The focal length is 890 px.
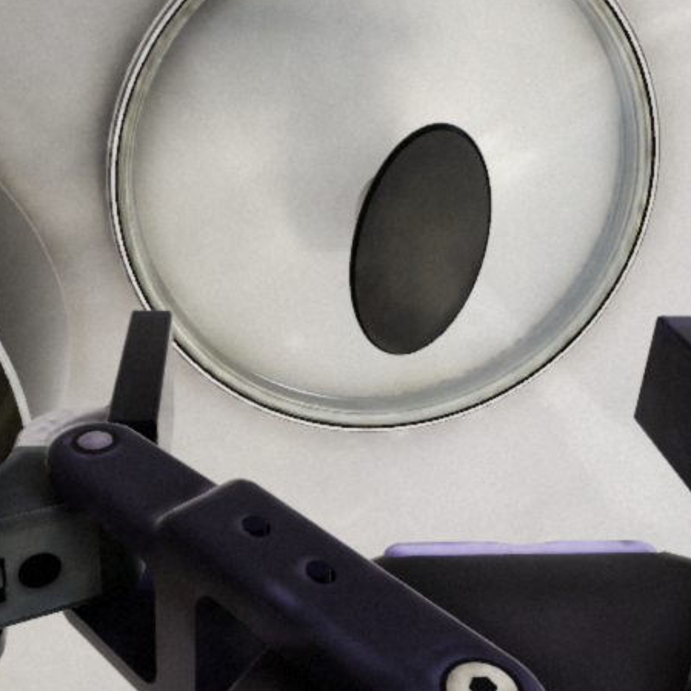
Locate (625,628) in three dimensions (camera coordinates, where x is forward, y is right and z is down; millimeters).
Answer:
(90, 28, 28)

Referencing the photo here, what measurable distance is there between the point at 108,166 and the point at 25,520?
0.566 ft

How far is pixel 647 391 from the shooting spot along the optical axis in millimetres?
165

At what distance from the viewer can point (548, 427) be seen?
335mm

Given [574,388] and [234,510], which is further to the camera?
[574,388]

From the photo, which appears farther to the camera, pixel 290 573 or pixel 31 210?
pixel 31 210

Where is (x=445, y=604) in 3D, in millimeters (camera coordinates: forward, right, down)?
(92, 10, 26)

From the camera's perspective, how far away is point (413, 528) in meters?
0.35

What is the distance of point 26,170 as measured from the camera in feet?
0.88

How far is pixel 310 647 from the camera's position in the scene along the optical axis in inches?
3.08

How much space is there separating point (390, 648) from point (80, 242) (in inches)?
9.03

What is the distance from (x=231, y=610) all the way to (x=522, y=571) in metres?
0.03

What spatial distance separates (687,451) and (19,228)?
0.614ft

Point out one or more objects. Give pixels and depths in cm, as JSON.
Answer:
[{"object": "clear glass lid", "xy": [342, 77], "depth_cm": 24.2}]

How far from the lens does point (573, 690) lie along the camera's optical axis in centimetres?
8.3

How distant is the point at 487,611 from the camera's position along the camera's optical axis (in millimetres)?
91

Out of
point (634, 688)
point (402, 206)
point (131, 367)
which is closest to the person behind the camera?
point (634, 688)

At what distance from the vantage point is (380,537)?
0.35 meters
